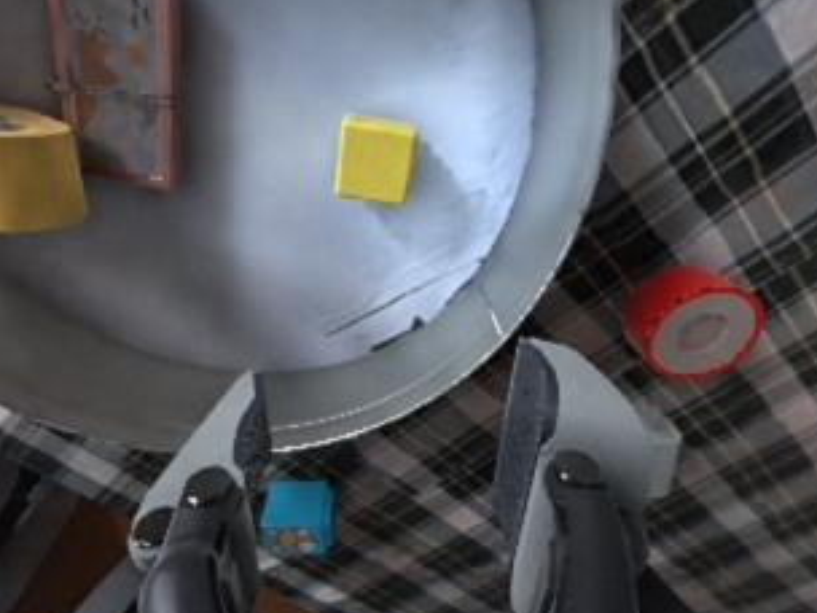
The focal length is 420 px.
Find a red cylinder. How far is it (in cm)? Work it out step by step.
Position in the image: (683, 305)
Endpoints: (650, 279), (733, 362)
Span in pixels = sqrt((733 - 650)^2 + (362 - 279)^2) = 117 px
Physical span ≈ 5.7 cm
Depth = focal length * physical span / span in pixels = 420 * 5.7 / 117 = 20.5 cm
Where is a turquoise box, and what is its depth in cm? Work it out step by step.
Position in the image: (291, 517)
Endpoints: (260, 518), (335, 518)
Span in pixels = 335 - 260 = 75 px
Physical span ≈ 4.5 cm
Depth = focal length * physical span / span in pixels = 420 * 4.5 / 75 = 25.2 cm
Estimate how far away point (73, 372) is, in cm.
19.1
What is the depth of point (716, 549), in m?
0.317
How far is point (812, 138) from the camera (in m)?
0.180
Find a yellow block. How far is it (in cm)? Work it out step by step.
Position in the image: (382, 178)
Endpoints: (369, 201), (381, 118)
Span in pixels = sqrt((381 - 369)^2 + (201 - 118)^2) = 84 px
Physical span ≈ 2.9 cm
Depth = focal length * physical span / span in pixels = 420 * 2.9 / 84 = 14.5 cm
